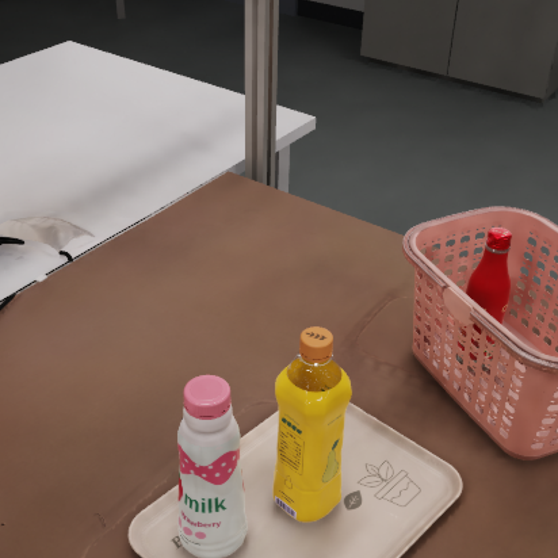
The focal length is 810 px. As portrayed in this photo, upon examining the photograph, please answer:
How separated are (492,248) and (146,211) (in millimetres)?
617

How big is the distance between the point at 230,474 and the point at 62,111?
1135 mm

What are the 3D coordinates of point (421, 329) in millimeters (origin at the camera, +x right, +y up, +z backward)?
(174, -62, -992)

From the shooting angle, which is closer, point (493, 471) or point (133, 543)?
point (133, 543)

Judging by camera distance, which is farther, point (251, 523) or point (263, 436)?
point (263, 436)

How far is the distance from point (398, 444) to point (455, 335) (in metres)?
0.139

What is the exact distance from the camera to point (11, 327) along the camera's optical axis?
107.4 cm

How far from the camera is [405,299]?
114.4cm

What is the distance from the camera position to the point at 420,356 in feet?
3.338

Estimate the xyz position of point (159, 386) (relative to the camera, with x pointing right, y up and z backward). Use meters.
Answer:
(-0.146, -0.131, -0.985)

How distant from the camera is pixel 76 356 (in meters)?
1.027

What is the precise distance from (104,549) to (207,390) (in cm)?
22.6

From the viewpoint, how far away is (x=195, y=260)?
121.4cm

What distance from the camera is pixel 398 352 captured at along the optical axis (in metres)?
1.049

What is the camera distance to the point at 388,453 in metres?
0.901

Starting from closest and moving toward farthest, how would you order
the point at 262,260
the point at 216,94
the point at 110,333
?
1. the point at 110,333
2. the point at 262,260
3. the point at 216,94

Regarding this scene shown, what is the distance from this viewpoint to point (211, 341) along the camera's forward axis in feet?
3.471

